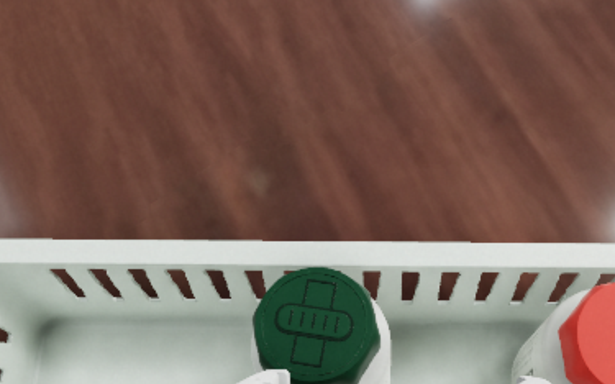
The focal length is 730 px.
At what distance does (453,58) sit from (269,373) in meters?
0.218

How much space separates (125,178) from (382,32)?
5.47 inches

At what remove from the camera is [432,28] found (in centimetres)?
35.3

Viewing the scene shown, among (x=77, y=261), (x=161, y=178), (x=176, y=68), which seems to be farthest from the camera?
(x=176, y=68)

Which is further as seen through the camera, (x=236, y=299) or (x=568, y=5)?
(x=568, y=5)

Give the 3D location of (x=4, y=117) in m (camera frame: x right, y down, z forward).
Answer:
(-0.139, -0.034, 0.347)

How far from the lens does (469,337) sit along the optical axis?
11.20 inches

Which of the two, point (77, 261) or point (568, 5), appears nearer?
point (77, 261)

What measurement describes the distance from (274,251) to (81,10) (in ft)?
0.628

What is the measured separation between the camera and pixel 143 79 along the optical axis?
35.1 cm

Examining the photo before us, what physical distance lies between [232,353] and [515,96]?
0.566 ft

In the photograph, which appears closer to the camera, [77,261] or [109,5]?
[77,261]

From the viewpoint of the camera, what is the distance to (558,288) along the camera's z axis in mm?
294

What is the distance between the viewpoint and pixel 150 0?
371 millimetres

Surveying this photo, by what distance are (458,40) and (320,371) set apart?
20.3cm

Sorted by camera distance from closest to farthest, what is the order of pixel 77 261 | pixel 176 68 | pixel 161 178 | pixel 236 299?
pixel 77 261
pixel 236 299
pixel 161 178
pixel 176 68

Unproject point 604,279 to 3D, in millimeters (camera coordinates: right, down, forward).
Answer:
(123, 36, 294)

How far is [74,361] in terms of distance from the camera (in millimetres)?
292

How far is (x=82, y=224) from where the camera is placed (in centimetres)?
32.1

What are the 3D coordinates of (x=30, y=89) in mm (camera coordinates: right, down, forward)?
(-129, -47, 353)

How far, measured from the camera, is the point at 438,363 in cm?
28.1

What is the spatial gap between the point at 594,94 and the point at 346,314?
189mm

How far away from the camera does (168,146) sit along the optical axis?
335 mm
